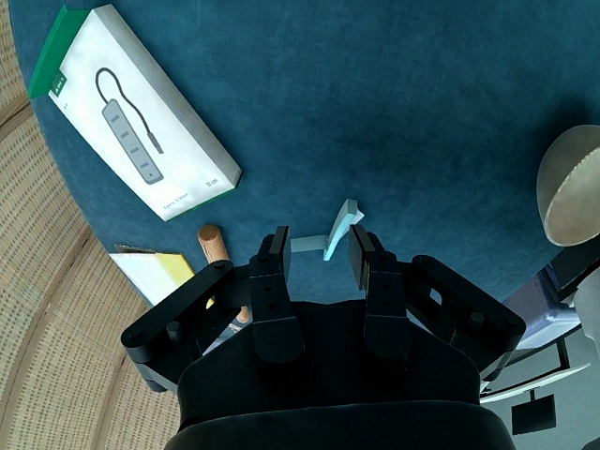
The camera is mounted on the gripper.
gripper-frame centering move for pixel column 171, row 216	left: 149 mm / down: 19 mm
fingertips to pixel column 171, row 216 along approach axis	98 mm
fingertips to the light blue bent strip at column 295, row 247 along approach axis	112 mm
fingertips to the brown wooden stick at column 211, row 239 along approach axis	110 mm
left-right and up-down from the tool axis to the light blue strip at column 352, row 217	right: 31 mm / down: 11 mm
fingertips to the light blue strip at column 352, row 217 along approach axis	77 mm
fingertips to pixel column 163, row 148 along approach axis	60 mm
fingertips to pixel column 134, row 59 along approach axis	30 mm
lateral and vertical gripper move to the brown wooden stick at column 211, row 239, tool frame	left: 111 mm / down: 51 mm
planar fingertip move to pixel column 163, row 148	left: 125 mm / up: 54 mm
